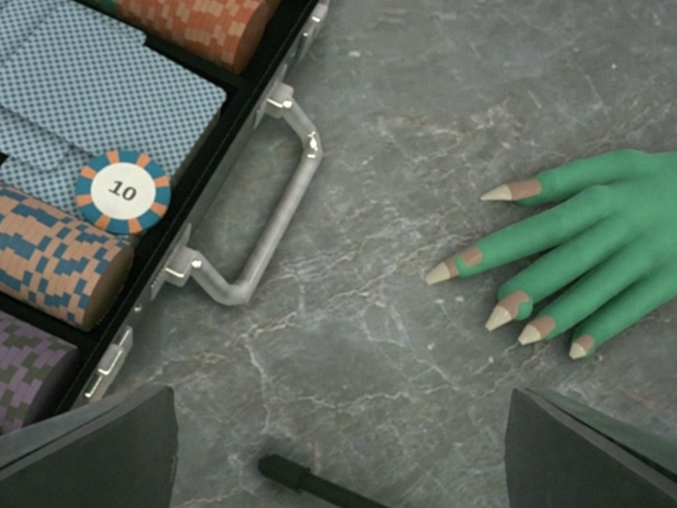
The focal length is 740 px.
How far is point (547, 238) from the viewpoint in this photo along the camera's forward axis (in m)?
0.365

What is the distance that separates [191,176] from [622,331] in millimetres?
227

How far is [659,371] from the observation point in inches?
14.50

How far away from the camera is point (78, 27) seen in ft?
1.144

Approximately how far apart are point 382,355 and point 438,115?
145 millimetres

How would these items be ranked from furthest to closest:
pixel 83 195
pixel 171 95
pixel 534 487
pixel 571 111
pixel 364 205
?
pixel 571 111 → pixel 364 205 → pixel 171 95 → pixel 83 195 → pixel 534 487

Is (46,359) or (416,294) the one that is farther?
(416,294)

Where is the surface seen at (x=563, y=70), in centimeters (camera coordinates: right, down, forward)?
(13.6, -11.1, 44.4)

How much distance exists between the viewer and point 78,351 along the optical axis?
0.288 m

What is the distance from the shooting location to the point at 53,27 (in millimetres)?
345

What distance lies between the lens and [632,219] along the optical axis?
1.215ft

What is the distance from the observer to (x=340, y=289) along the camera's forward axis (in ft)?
1.155

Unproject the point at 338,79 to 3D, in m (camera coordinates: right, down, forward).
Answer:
(0.000, -0.095, 0.406)

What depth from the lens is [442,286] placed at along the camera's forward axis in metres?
0.364

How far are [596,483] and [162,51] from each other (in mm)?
340

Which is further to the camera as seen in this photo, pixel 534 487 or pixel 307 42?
pixel 307 42

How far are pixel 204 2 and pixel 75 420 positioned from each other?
31.3 cm
